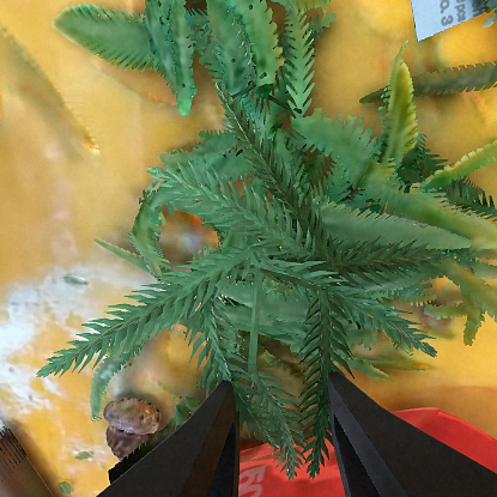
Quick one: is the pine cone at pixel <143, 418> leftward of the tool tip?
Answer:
yep
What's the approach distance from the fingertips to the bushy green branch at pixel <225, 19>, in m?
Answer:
0.093
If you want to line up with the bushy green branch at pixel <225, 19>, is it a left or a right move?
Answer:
left
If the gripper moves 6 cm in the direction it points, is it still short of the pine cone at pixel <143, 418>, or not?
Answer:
yep
